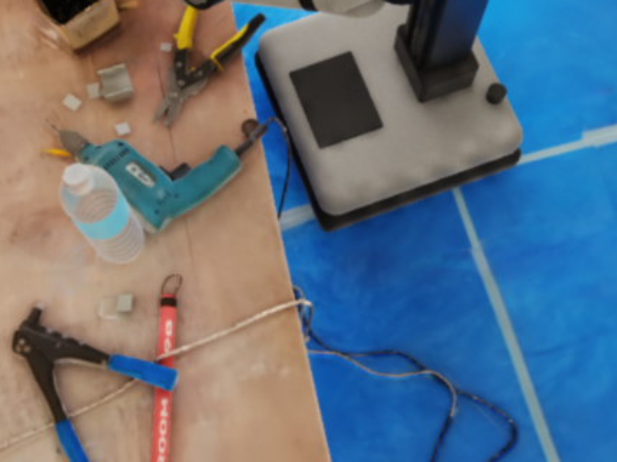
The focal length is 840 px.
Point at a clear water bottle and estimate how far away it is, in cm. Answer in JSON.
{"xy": [105, 200], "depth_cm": 105.0}
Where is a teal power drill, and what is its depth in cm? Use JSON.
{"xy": [145, 193], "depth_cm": 121.7}
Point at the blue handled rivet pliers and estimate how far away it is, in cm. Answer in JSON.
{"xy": [29, 348], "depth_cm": 121.3}
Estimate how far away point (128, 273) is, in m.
1.252
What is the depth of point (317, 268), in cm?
197.2
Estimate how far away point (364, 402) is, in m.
1.885
